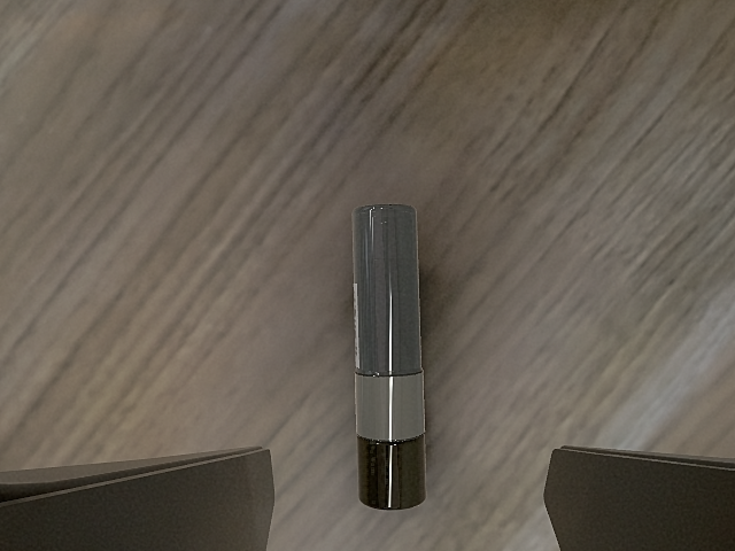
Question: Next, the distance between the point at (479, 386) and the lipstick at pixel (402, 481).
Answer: 0.035 m.

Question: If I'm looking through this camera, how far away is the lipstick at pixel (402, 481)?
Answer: 0.139 m.

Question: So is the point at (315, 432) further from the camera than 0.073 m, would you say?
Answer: Yep.

